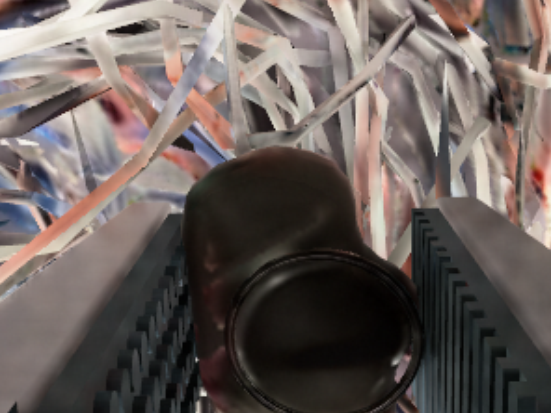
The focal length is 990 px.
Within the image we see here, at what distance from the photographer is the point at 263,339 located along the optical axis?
103mm

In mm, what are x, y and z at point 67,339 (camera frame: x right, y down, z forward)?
(-14, 9, 66)

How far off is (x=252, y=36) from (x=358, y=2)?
21mm

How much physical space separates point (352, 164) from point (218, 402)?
62mm

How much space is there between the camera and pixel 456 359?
0.08m

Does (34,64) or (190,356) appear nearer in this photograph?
(190,356)

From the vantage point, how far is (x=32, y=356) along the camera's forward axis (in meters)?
0.06

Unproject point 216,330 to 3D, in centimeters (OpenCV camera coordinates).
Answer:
(-0.6, 1.3, 10.4)

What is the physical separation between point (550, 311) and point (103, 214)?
0.11 m

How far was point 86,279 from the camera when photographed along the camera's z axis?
8.1cm

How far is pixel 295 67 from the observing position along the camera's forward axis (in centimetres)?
15.0

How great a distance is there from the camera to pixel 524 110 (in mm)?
156

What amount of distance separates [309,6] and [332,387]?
0.07 meters

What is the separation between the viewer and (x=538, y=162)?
0.16 meters

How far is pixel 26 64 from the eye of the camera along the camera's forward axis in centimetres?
14.5

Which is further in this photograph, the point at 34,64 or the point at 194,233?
the point at 34,64

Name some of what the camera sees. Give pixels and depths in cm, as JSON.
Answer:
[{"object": "small dark cylinder", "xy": [261, 239], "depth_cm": 9.9}]
